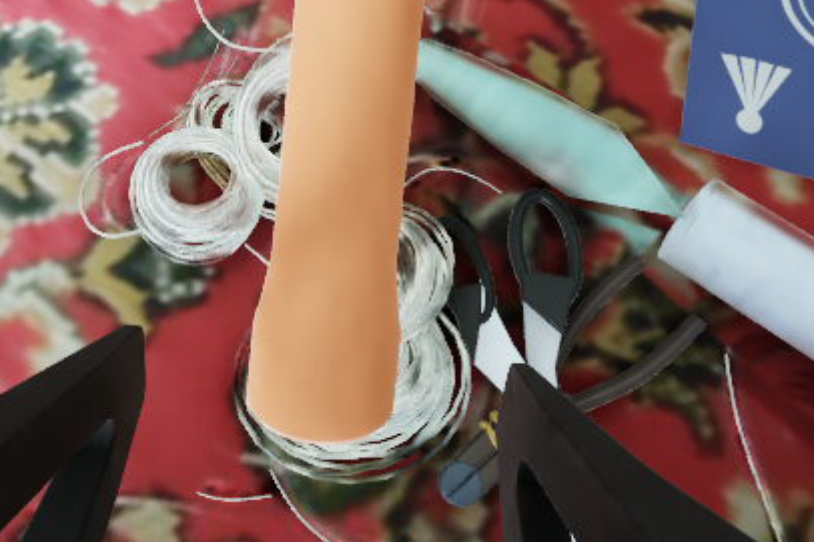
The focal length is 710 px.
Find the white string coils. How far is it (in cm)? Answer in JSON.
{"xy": [247, 151], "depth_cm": 23.0}
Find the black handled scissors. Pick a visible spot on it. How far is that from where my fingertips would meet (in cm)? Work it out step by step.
Where the fingertips would meet: at (324, 375), depth ≈ 11.4 cm
Black handled scissors: at (540, 318), depth ≈ 22.6 cm
Forward = object depth − fingertip depth = 22.6 − 11.4 = 11.2 cm
Right of the fingertips ≈ 6.5 cm
Down from the fingertips ≈ 1.2 cm
Distance = √(forward² + right² + down²) = √(11.2² + 6.5² + 1.2²) = 13.0 cm
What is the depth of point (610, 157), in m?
0.226
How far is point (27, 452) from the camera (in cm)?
7.4
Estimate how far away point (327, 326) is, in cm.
12.5
